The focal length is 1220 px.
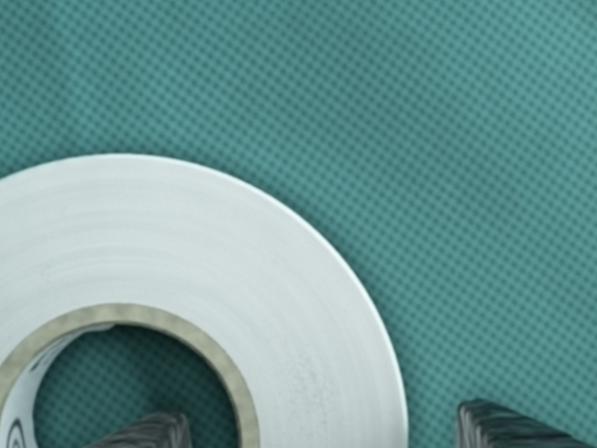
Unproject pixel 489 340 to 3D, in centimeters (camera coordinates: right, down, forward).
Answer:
(2.9, 1.8, 18.2)

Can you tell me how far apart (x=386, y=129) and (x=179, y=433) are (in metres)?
0.06

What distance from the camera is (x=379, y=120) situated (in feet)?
0.60

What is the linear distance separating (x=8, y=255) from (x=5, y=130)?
28mm

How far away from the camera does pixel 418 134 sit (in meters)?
0.18

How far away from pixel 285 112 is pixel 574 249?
4.8cm

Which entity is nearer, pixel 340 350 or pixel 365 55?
pixel 340 350

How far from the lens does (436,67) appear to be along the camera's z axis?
183 mm

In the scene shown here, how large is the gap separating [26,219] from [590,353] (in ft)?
0.28

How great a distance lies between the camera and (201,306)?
16.3cm

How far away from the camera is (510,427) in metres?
0.14

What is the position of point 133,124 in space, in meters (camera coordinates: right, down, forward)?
(-0.025, -0.015, 0.184)

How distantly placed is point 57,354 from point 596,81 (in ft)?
0.30

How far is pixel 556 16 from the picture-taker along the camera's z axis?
0.601ft

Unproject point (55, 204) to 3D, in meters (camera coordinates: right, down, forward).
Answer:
(-0.032, -0.003, 0.164)

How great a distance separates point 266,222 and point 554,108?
5.0 centimetres

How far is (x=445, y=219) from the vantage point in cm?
18.3

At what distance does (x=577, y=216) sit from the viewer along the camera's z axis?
0.18 meters

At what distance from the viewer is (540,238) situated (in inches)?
7.19
